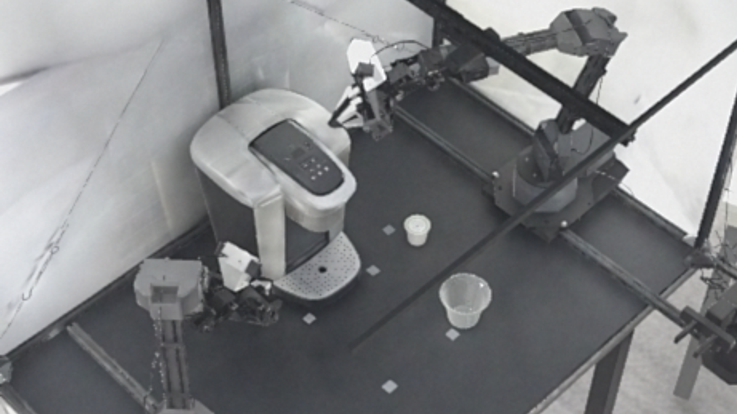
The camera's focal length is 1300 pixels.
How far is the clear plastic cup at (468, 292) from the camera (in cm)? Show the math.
Real span ≈ 9.5 cm
Opposite edges: (447, 314), (482, 279)
Span in the image = √((482 - 447)² + (314 - 279)²) = 49 px
Depth = focal length × real span / span in the image = 1300 × 9.5 / 49 = 252.0 cm
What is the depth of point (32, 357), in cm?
242.7
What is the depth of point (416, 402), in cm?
238.4
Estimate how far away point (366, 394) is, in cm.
239.3
